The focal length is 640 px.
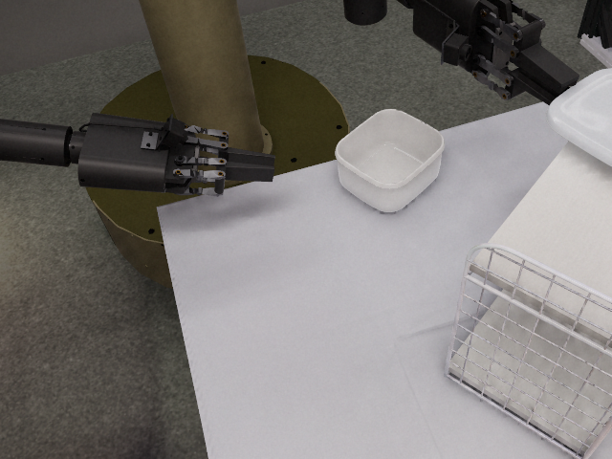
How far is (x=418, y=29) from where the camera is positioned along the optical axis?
2.445 feet

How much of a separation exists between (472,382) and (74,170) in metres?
1.506

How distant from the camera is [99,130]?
71.9 cm

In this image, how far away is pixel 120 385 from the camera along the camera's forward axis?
55.28 inches

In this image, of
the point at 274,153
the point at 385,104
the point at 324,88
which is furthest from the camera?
the point at 385,104

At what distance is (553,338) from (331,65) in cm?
154.1

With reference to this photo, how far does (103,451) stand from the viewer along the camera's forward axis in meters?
1.312

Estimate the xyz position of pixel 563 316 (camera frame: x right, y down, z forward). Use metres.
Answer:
(0.200, 0.068, 0.494)

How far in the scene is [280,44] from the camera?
85.15 inches

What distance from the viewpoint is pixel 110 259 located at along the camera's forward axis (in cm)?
163.3

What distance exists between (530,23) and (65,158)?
0.517 meters

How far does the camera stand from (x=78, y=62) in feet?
7.213

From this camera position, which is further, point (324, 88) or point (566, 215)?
point (324, 88)

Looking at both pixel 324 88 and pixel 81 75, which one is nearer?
pixel 324 88

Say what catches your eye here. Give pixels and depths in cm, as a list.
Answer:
- white plastic food container [384,148]: 90.6 cm

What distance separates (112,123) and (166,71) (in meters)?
0.405

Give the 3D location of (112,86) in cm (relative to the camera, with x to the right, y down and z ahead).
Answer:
(-63.9, -47.1, 209.6)

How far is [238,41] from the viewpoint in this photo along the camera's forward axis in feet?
3.557
